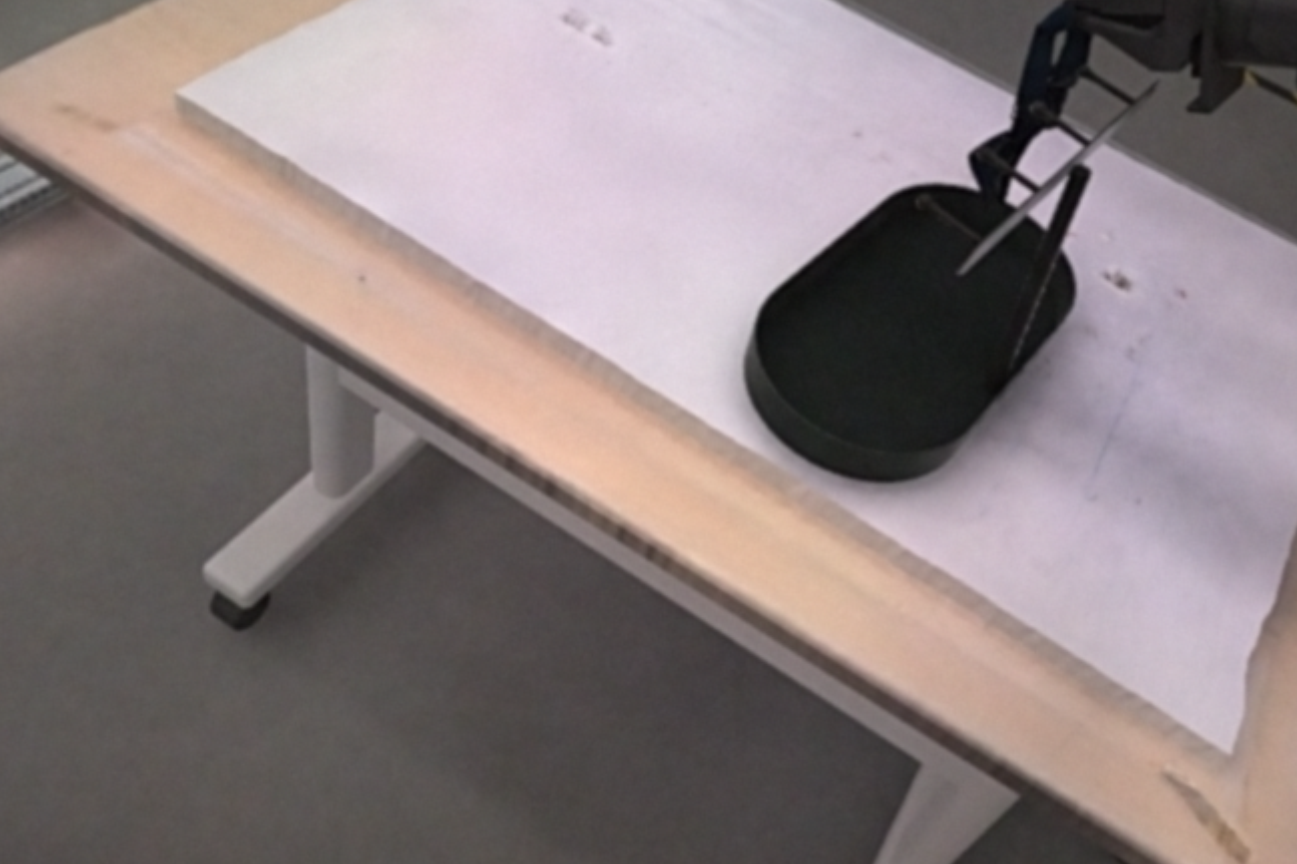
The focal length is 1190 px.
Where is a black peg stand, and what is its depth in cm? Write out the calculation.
Pixel: (939, 335)
Endpoints: (907, 186), (1042, 350)
Size in the image = sqrt((1042 - 907)**2 + (350 - 186)**2) = 212 px
Physical size ~ 15.8 cm
Depth = focal length * physical size / size in the image = 1190 * 15.8 / 212 = 88.7 cm
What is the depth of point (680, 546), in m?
0.697
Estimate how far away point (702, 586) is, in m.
0.693
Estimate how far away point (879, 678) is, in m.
0.670
